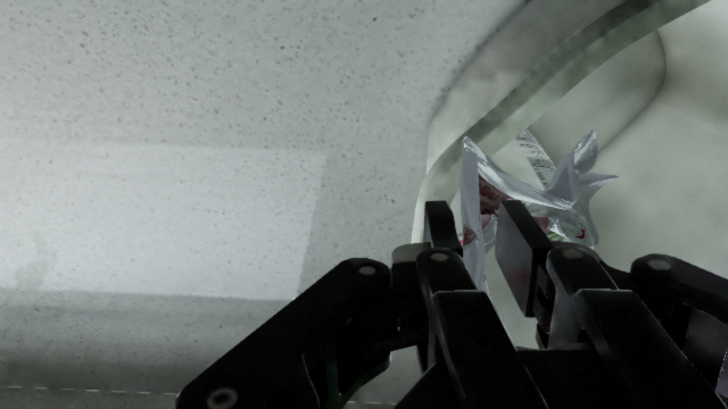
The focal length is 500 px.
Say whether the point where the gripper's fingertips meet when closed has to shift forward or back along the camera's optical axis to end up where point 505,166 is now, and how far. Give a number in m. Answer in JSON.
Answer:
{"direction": "forward", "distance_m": 0.216}

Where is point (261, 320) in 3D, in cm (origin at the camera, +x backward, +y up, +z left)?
(-59.2, -13.7, 12.1)

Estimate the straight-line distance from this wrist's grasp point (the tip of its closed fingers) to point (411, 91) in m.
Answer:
0.298

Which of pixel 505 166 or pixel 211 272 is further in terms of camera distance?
pixel 211 272

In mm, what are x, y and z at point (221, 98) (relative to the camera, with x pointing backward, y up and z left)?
(-455, 96, 129)

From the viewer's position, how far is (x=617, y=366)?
84mm

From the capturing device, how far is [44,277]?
0.566m

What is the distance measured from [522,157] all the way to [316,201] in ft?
0.688

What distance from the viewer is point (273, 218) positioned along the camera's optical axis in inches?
20.44

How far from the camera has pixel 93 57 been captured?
43.9 cm

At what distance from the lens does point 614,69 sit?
0.427m

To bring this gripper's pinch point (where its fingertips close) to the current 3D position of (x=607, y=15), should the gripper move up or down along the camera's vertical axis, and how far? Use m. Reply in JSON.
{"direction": "up", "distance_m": 0.095}

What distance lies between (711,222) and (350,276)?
1.066ft

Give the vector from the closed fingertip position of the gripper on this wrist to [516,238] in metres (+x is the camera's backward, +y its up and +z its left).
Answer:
(0.024, -0.002, -0.008)

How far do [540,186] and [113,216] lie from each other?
1.384 feet

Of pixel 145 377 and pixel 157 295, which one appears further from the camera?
pixel 145 377

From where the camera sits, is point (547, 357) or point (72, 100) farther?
point (72, 100)

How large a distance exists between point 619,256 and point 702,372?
297 millimetres

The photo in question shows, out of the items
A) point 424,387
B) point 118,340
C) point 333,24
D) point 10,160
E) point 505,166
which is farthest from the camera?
point 118,340

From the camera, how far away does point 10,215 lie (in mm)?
524

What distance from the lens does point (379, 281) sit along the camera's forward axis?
0.379ft

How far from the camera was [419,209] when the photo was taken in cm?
29.4

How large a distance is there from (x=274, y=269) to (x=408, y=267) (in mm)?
439

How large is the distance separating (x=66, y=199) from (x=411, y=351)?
0.417m

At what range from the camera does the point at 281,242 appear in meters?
0.534

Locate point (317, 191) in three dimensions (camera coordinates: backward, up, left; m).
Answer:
(-0.502, 0.013, 0.046)

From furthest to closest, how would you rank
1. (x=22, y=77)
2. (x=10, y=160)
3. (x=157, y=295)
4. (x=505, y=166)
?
1. (x=157, y=295)
2. (x=10, y=160)
3. (x=22, y=77)
4. (x=505, y=166)
